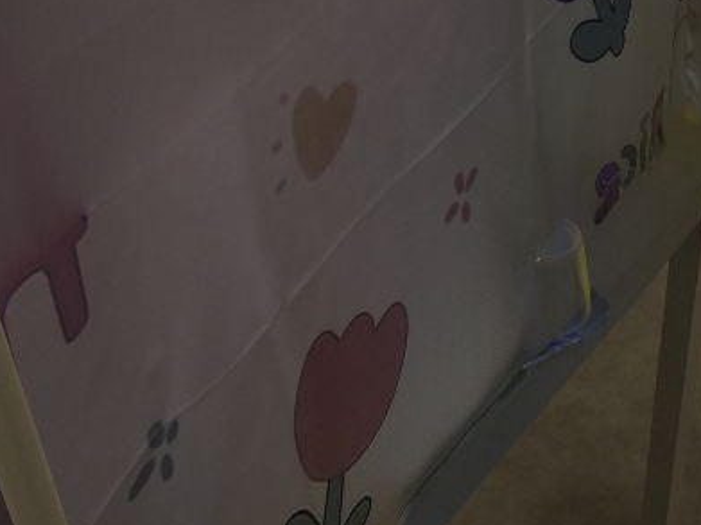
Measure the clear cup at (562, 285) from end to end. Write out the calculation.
Physical size ~ 9.9 cm
Edges: (556, 229), (567, 332)
Size in the image = sqrt((567 - 556)**2 + (332 - 229)**2) = 104 px
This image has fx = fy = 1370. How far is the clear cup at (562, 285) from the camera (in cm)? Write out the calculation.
Distance = focal length * physical size / size in the image = 1370 * 9.9 / 104 = 130.4 cm
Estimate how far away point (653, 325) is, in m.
2.365
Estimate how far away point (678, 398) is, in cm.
174.2
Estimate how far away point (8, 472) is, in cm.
52.9
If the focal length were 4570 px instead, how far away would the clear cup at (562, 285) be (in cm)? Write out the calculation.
Distance = focal length * physical size / size in the image = 4570 * 9.9 / 104 = 435.0 cm
